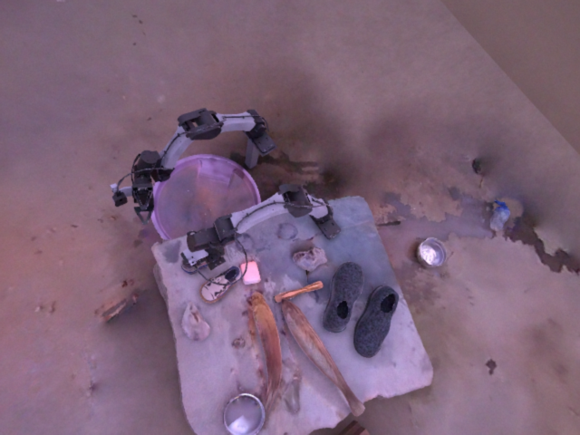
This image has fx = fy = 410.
how far the dark shoe seen at (375, 306) from the small metal bowl seen at (246, 420)
Reply in plain English.
Answer: Between the dark shoe seen at (375, 306) and the small metal bowl seen at (246, 420), the distance is 0.61 m.
does the dark shoe seen at (375, 306) sit closer to the lens than the spot at (424, 40) does
True or false?
Answer: True.
I'm checking: the silver metal bowl seen at (433, 256) further than 1 m from the camera? True or false?
Answer: True.
Can you tell how far the small metal bowl seen at (246, 420) is from the camera? Reply in plain English.
Answer: The distance from the camera to the small metal bowl seen at (246, 420) is 1.41 m.
What's the spatial distance between the spot at (261, 336) and the silver metal bowl seen at (433, 256)? Reply in plain English.
Answer: The distance from the spot at (261, 336) to the silver metal bowl seen at (433, 256) is 1.08 m.
